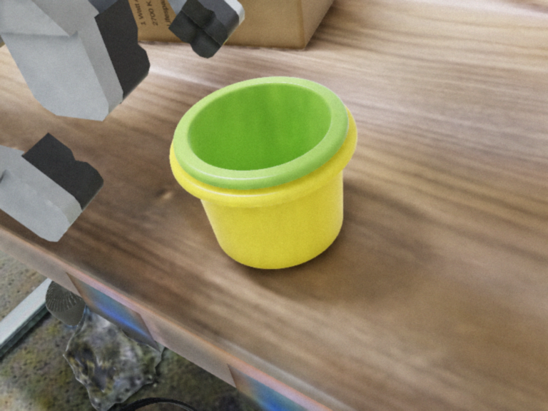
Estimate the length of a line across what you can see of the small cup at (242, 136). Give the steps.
Physical span: about 4.9 cm
Edges: (174, 150), (348, 115)
Span in pixels = sqrt((348 - 174)^2 + (150 - 115)^2) = 177 px
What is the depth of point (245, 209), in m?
0.150
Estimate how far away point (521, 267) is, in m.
0.157
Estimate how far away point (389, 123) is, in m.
0.214
